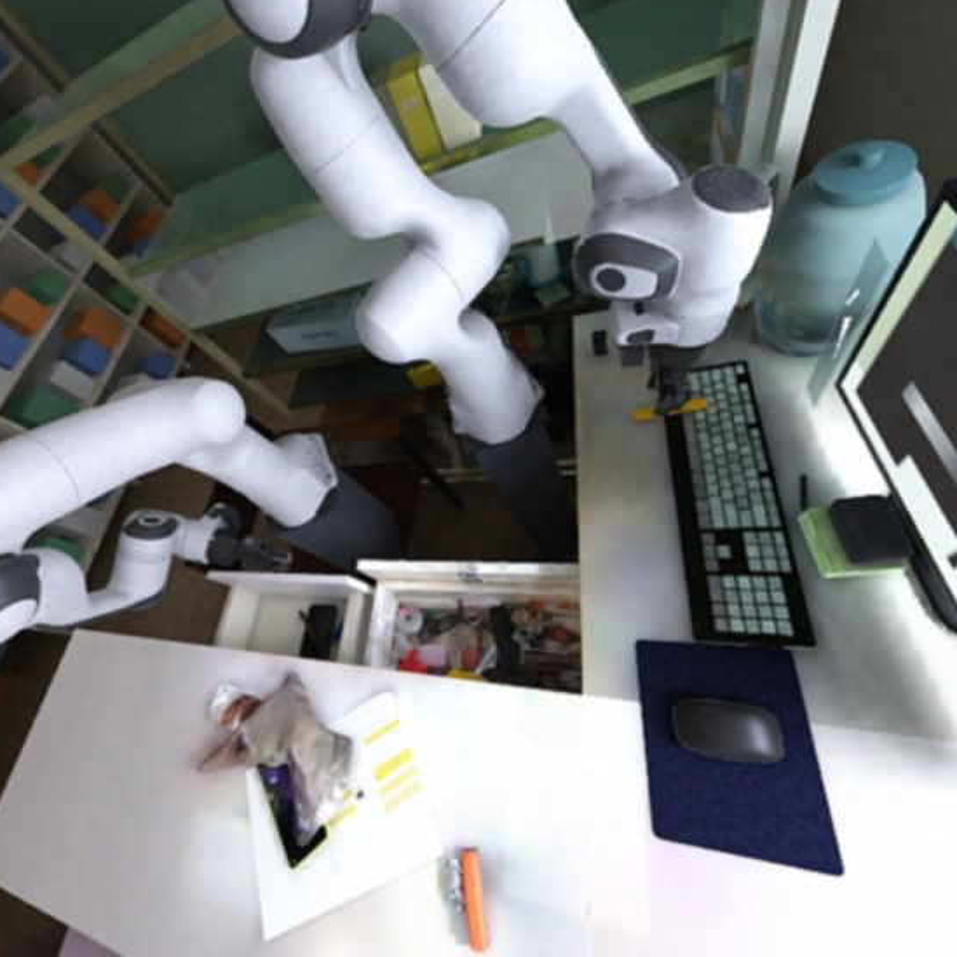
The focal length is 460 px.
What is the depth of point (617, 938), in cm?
51.0
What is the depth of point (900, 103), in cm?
120.2
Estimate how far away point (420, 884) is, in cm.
60.2
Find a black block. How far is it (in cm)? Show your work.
Pixel: (877, 536)
Endpoints: (844, 498), (868, 575)
Span in pixels = sqrt((868 - 844)^2 + (575 - 498)^2) = 81 px
Real span ≈ 10.0 cm
Depth = focal length * real span / span in pixels = 460 * 10.0 / 81 = 56.8 cm
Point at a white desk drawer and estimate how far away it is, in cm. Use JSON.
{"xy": [558, 576], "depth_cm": 76.1}
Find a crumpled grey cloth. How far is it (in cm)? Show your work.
Pixel: (291, 729)
Endpoints: (245, 720), (336, 811)
Span in pixels = sqrt((336 - 245)^2 + (811 - 720)^2) = 129 px
Real span ≈ 20.9 cm
Depth = focal length * real span / span in pixels = 460 * 20.9 / 129 = 74.5 cm
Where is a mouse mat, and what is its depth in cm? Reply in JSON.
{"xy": [673, 671], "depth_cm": 59.9}
